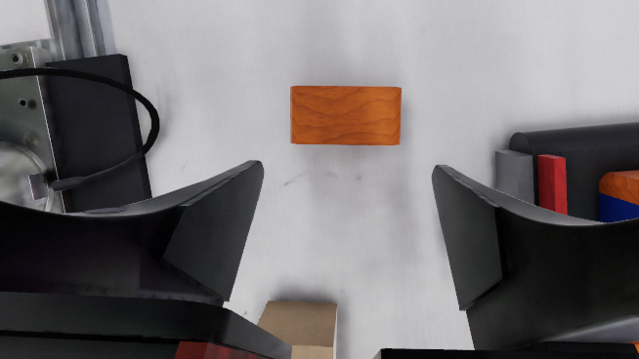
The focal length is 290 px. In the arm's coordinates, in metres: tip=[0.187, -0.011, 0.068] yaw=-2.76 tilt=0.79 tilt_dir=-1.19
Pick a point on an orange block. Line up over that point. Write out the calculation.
Orange block: pixel (352, 112)
Going straight down, the gripper lands at: (350, 144)
Gap right in the picture ≈ 0.002 m
Gap up in the picture ≈ 0.023 m
Picture right, in the arm's axes = (cos(yaw), sin(yaw)) = (cos(-2.76), sin(-2.76)) = (-0.928, -0.372)
Picture up, in the arm's axes = (-sin(yaw), cos(yaw)) = (0.372, -0.928)
Move = gap right × picture right + gap up × picture up = 0.002 × (-0.928, -0.372) + 0.023 × (0.372, -0.928) = (0.007, -0.022) m
Goal = tip + move = (0.187, -0.011) + (0.007, -0.022) = (0.194, -0.033) m
Distance to move = √(0.007² + (-0.022)²) = 0.023 m
Lined up before the move (within 0.02 m)? 0.023 ≥ 0.02, so no
